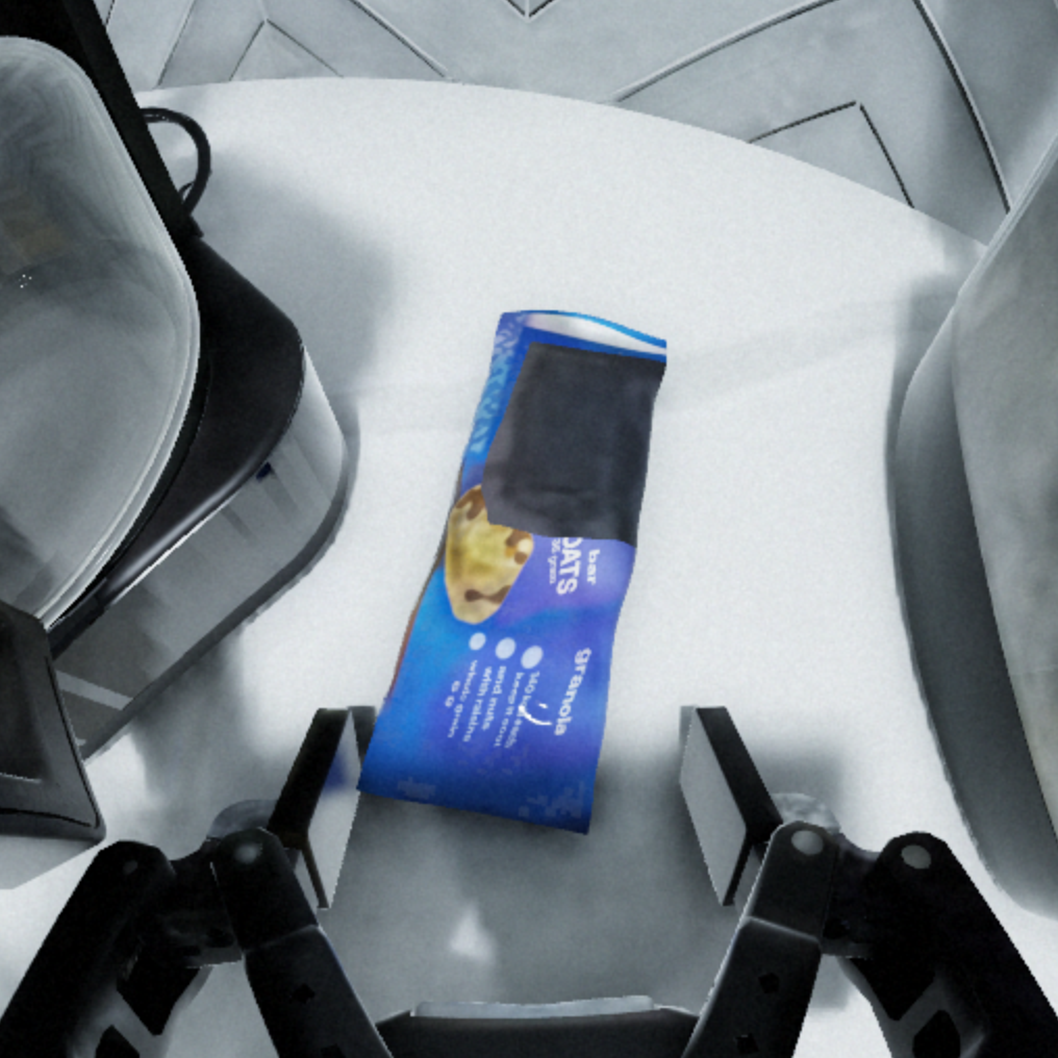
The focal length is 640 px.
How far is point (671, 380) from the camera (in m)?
0.174
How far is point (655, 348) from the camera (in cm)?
16.9
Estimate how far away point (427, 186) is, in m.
0.211
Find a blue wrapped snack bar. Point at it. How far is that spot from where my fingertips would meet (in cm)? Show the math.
Where the fingertips would meet: at (520, 723), depth ≈ 13.8 cm
Blue wrapped snack bar: at (496, 709), depth ≈ 13.4 cm
Ahead = object depth - fingertip depth = 13.4 - 13.8 = -0.4 cm
Right of the fingertips ≈ -0.5 cm
Down from the fingertips ≈ -0.4 cm
Distance = sqrt(ahead^2 + right^2 + down^2) = sqrt((-0.4)^2 + (-0.5)^2 + (-0.4)^2) = 0.8 cm
